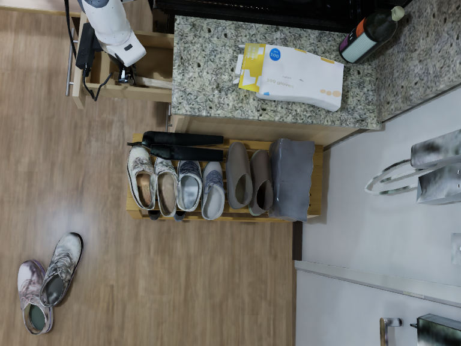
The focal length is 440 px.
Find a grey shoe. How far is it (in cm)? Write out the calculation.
Location: (71, 248)
Opposite edges: (48, 307), (75, 233)
Apparent span = √((75 - 48)² + (307 - 233)²) = 79 px
Physical span ≈ 31.5 cm
Depth = focal length · physical span / apparent span = 440 · 31.5 / 79 = 175.4 cm
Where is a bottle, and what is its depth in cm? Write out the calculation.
Location: (377, 33)
Opposite edges: (357, 25), (379, 47)
Apparent span = √((379 - 357)² + (47 - 25)²) = 31 px
Physical span ≈ 8.4 cm
Depth = focal length · physical span / apparent span = 440 · 8.4 / 31 = 119.2 cm
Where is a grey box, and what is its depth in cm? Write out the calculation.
Location: (296, 179)
Opposite edges: (285, 220), (292, 140)
Apparent span = √((292 - 285)² + (220 - 140)²) = 80 px
Physical span ≈ 27.6 cm
Depth = focal length · physical span / apparent span = 440 · 27.6 / 80 = 151.8 cm
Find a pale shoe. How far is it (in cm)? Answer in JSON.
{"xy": [162, 171], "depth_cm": 151.3}
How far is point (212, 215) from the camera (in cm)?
157.0
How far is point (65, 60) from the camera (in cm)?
202.2
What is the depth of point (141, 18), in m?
2.114
